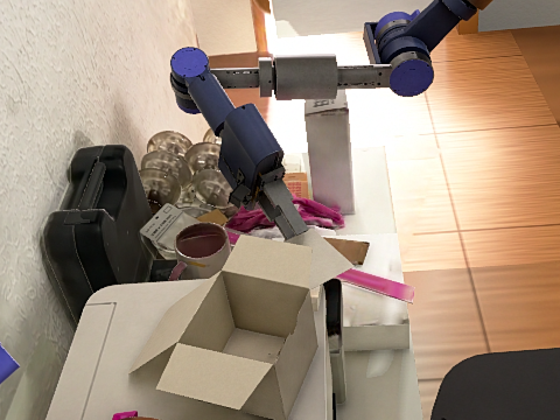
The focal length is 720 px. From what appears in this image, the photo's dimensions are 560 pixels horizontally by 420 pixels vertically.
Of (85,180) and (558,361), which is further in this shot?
(558,361)

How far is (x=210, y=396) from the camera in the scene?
0.696 metres

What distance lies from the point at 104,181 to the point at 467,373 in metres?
0.745

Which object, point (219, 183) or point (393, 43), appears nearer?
point (393, 43)

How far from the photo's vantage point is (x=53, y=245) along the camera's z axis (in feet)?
3.364

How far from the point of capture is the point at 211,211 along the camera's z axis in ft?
4.141

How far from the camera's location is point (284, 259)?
816 millimetres

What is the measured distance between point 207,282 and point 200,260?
207 millimetres

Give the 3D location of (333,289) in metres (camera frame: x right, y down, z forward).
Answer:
(0.070, 0.105, 0.936)

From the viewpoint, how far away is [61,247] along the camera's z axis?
102.5 centimetres

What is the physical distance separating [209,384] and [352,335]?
37.5 cm

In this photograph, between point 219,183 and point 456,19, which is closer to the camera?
point 456,19

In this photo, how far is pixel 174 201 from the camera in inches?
52.41

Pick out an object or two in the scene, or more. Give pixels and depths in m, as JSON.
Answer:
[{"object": "long pink strip", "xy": [377, 284], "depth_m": 1.078}, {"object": "open cardboard box", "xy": [261, 287], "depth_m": 0.814}]

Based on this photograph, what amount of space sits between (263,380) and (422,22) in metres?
0.657

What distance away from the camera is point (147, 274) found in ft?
3.977

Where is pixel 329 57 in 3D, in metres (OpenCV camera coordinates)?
(0.076, -0.234, 1.099)

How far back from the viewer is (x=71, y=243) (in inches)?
40.26
